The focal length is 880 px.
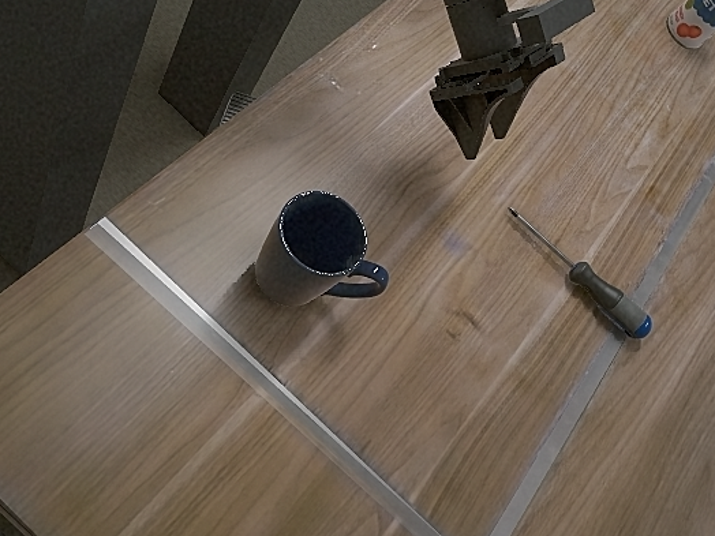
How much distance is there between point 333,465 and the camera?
0.819m

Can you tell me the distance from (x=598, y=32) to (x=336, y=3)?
46.11 inches

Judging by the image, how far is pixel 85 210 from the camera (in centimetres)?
165.3

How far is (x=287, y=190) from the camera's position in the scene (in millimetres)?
915

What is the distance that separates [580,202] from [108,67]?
0.649 meters

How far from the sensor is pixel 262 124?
3.068ft

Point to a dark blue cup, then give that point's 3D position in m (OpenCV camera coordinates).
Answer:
[317, 262], at (-0.040, -0.006, 0.877)

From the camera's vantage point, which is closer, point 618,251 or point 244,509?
point 244,509

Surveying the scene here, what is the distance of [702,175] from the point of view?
1.190 meters

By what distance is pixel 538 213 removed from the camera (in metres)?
1.042

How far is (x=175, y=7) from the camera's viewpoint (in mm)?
2061

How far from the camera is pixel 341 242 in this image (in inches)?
33.02

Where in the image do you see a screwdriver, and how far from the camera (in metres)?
[637,319], 0.993 metres

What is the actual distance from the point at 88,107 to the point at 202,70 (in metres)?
0.584

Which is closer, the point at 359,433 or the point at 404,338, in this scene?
the point at 359,433

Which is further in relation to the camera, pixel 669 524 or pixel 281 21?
pixel 281 21

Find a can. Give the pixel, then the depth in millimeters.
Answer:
(714,10), 1220 millimeters

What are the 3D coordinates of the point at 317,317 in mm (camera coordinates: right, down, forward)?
(-39, 48, 872)

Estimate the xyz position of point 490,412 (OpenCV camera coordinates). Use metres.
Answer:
(0.137, 0.149, 0.908)

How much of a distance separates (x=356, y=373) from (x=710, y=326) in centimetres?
49.0
